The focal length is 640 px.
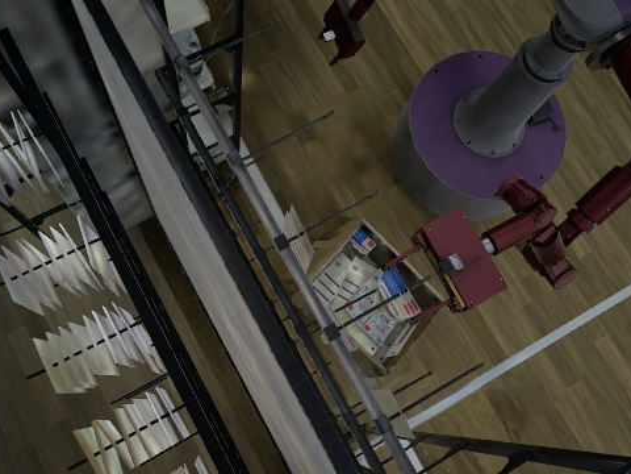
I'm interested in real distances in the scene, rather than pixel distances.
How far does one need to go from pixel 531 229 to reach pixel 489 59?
1.31 meters

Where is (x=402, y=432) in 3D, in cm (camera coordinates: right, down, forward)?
(14.1, 31.4, 102.7)

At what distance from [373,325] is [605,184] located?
917 millimetres

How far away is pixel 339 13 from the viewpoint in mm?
1999

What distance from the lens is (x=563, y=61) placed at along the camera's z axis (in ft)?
5.60

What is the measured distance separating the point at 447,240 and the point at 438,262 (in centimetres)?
4.2

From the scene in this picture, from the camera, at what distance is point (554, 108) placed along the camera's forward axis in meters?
2.25

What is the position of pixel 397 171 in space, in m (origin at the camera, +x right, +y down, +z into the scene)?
(0.306, -0.242, 2.372)

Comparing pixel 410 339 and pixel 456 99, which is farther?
pixel 456 99

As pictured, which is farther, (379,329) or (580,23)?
(379,329)

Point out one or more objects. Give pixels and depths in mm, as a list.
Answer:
- blue white packet [358, 240]: 2107 mm
- flat pale packet [351, 277]: 2159 mm

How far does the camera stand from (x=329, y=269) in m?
2.17

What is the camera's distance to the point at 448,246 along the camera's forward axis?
109.7cm

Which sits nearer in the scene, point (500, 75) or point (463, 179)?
point (500, 75)

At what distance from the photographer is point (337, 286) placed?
85.10 inches

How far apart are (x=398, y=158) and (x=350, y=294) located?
54.7 cm

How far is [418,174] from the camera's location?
7.274 ft

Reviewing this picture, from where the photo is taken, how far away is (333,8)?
201.9 centimetres
